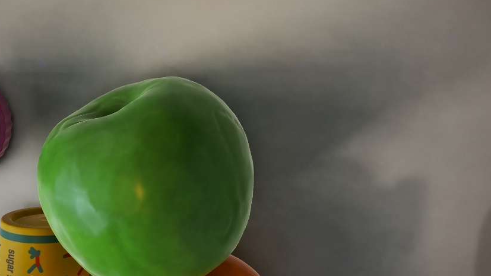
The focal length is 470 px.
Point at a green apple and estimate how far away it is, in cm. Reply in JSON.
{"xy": [168, 208], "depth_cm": 14.3}
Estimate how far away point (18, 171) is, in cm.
22.1
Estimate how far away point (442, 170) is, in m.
0.22
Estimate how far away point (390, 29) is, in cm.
20.3
